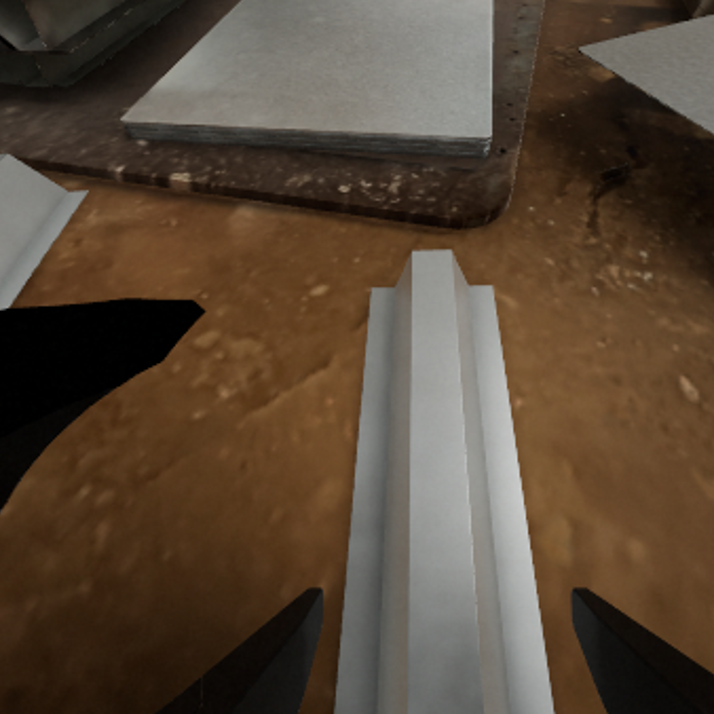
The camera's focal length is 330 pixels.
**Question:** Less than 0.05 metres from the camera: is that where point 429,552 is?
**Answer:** no

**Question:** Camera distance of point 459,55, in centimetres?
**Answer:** 27.6

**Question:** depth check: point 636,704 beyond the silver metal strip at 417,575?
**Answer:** no

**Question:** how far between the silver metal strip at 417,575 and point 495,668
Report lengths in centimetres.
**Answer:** 4.0

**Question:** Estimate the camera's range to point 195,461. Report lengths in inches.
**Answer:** 7.4

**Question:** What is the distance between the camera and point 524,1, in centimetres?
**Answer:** 34.5

